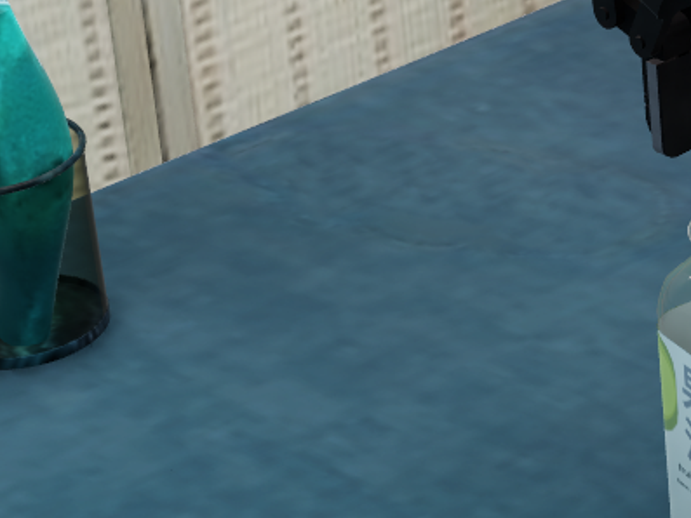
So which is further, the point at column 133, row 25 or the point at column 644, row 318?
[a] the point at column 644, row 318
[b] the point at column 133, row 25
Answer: b
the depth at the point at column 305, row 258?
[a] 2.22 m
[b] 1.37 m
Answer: b
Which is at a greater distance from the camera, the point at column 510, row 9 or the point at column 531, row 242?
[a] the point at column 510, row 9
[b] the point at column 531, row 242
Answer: a
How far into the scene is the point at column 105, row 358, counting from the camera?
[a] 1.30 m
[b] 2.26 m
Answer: a
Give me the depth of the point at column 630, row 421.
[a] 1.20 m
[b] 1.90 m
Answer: a
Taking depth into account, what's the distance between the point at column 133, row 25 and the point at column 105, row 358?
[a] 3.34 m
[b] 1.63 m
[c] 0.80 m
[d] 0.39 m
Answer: d
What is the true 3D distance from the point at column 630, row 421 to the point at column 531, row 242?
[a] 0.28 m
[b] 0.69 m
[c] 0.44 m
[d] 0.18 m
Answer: d
